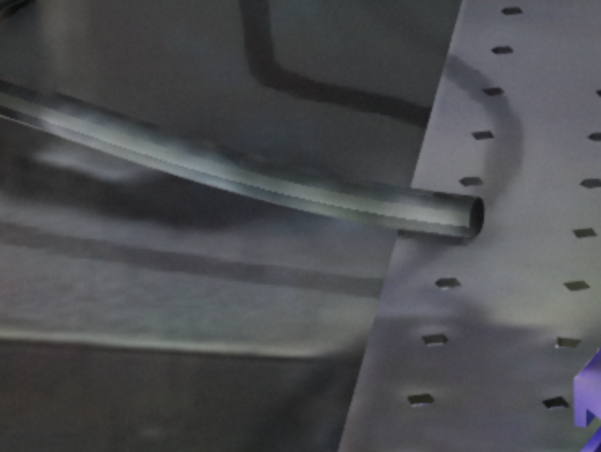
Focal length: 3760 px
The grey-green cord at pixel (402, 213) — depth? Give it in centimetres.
76.5 centimetres.
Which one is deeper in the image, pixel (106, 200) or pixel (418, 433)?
Pixel (106, 200).
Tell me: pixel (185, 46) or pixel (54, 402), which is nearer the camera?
Pixel (54, 402).
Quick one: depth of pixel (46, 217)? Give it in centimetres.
81.5 centimetres.
